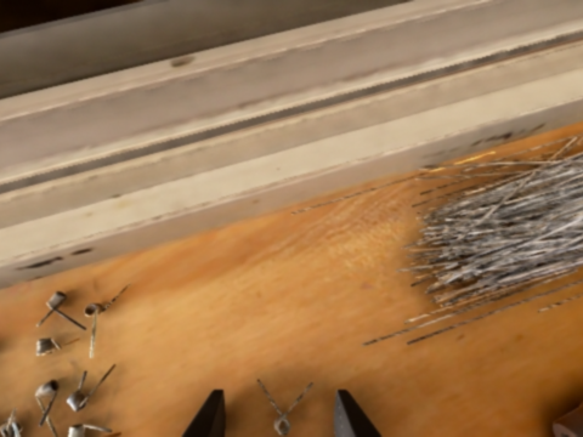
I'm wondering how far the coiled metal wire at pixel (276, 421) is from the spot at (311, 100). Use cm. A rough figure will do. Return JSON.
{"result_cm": 10}
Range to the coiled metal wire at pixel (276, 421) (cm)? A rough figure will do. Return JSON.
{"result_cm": 9}
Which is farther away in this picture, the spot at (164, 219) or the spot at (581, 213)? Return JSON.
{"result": "spot at (581, 213)"}
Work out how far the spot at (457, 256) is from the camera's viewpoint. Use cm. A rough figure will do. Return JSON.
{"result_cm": 11}
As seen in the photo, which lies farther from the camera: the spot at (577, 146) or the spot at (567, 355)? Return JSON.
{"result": "spot at (577, 146)"}
